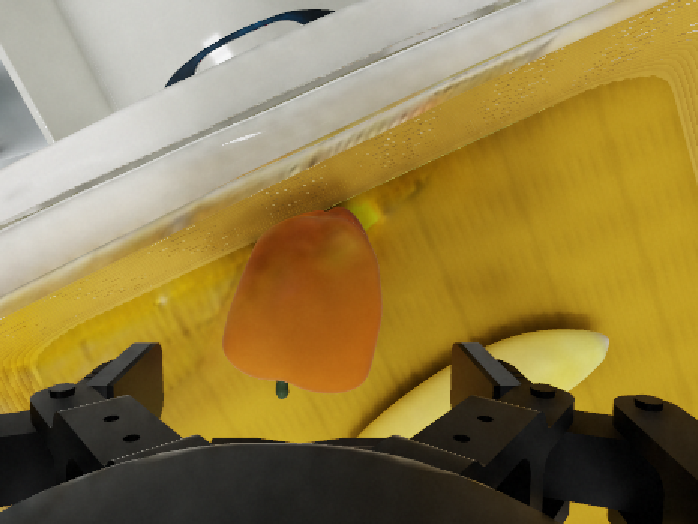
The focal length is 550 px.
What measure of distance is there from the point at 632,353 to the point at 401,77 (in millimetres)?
187

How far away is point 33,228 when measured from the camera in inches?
10.47

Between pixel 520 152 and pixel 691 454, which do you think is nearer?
pixel 691 454

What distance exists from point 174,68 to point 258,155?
1.098 feet

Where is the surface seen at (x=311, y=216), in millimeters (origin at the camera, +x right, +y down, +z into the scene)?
(-16, -19, 226)

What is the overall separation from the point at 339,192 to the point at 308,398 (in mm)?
114

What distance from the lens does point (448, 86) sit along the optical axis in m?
0.187

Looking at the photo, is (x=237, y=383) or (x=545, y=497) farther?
(x=237, y=383)

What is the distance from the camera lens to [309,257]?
211 millimetres

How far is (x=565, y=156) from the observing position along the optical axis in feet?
0.854

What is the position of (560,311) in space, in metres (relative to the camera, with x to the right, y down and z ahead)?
(0.107, 0.025, 0.288)

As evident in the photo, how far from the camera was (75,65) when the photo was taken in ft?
1.629

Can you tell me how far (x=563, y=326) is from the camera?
0.291 meters

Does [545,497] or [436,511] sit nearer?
[436,511]

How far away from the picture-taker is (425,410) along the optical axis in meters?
0.268

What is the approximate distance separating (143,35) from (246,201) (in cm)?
40.4

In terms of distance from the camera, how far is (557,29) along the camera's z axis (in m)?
0.185

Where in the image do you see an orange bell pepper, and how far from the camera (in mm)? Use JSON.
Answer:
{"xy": [311, 338], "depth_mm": 217}
